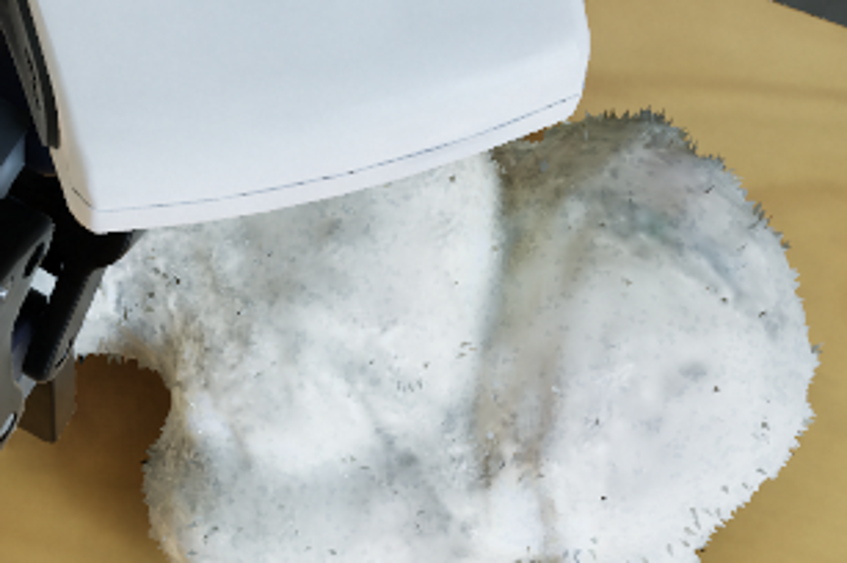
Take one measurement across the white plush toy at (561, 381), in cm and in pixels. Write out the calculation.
Real size: about 11.1 cm
Opposite edges: (143, 493), (805, 316)
Size in the image = sqrt((805 - 143)^2 + (493 - 316)^2) = 685 px
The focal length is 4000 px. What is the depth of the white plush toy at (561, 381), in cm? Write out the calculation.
Distance from the camera = focal length * real size / size in the image = 4000 * 11.1 / 685 = 64.8 cm
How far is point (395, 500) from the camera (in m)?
0.651
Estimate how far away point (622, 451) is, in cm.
64.1
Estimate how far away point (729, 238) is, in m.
0.648
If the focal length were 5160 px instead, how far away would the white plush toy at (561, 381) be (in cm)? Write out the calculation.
Distance from the camera = focal length * real size / size in the image = 5160 * 11.1 / 685 = 83.6 cm
